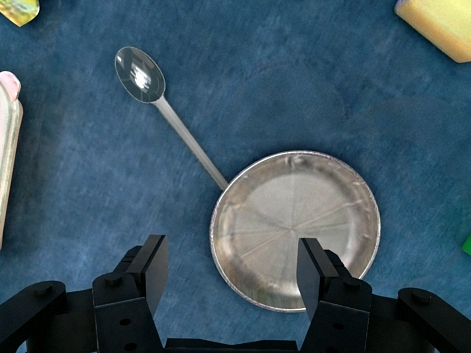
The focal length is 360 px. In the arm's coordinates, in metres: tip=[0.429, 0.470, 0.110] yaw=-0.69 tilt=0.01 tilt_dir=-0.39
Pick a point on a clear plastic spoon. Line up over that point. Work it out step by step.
Clear plastic spoon: pixel (136, 66)
Going straight down, the gripper lands at: (231, 187)
Gap right in the image: about -0.075 m
Gap up in the image: about 0.090 m
Image right, in the arm's axes = (cos(yaw), sin(yaw)) = (cos(-0.69), sin(-0.69)) = (0.771, -0.637)
Image up, in the arm's axes = (-sin(yaw), cos(yaw)) = (0.637, 0.771)
Move = gap right * image right + gap up * image up = -0.075 * (0.771, -0.637) + 0.090 * (0.637, 0.771) = (0.000, 0.117) m
New position = tip + move = (0.429, 0.470) + (0.000, 0.117) = (0.429, 0.587) m
Length of the move = sqrt(0.000^2 + 0.117^2) = 0.117 m
Lined up already (within 0.02 m)? 0.117 >= 0.02, so no
